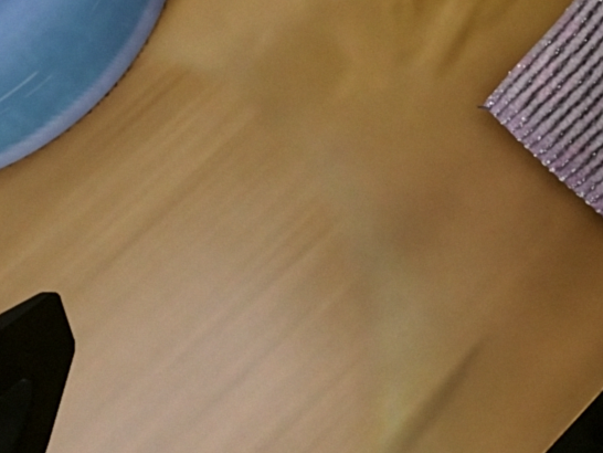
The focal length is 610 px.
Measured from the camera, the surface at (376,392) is 0.253 meters away.
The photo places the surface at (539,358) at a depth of 0.248 meters.
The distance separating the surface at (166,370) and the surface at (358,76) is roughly 0.148 meters.
